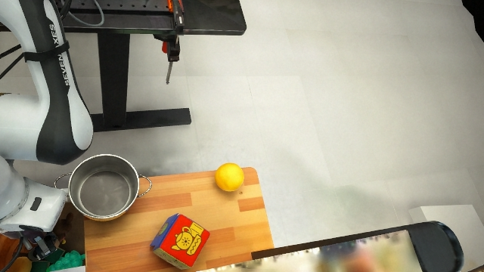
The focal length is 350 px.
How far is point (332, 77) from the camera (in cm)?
189.4
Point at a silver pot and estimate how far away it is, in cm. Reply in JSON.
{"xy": [113, 181], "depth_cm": 75.0}
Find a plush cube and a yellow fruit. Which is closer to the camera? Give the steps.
Plush cube: at (187, 242), depth ≈ 67.4 cm
Yellow fruit: at (224, 180), depth ≈ 78.3 cm
Depths: 67.4 < 78.3
Closer: plush cube
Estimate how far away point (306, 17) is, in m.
2.015
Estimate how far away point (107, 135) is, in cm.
137.0
